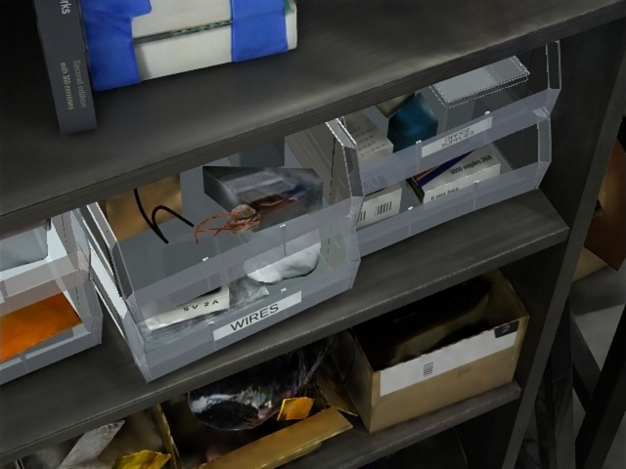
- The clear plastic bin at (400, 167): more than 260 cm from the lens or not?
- No.
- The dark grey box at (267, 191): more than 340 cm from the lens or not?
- No.
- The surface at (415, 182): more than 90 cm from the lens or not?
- Yes.
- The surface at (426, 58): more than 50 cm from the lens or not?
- Yes.
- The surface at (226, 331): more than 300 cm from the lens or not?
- No.
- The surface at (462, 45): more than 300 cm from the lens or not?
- No.
